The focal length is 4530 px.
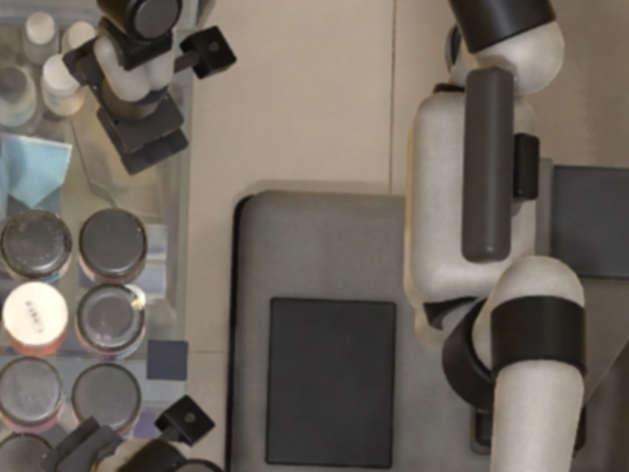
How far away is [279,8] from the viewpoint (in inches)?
221.97

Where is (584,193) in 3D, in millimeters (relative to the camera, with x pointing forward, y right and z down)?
(4349, 258, -40)

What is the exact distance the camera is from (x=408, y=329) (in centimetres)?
536.3

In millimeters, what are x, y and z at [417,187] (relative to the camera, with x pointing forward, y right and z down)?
(4234, 96, -45)

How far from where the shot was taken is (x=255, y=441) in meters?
5.333

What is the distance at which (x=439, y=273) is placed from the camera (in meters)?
4.208

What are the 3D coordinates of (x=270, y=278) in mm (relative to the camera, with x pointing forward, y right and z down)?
(5368, -52, 50)

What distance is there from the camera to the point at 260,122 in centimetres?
560.9

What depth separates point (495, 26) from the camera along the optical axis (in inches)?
163.24

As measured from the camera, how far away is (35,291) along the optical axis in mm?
4481

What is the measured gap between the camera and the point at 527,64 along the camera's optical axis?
13.612 ft

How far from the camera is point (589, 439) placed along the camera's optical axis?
17.546ft

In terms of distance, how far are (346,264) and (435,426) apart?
0.718 ft
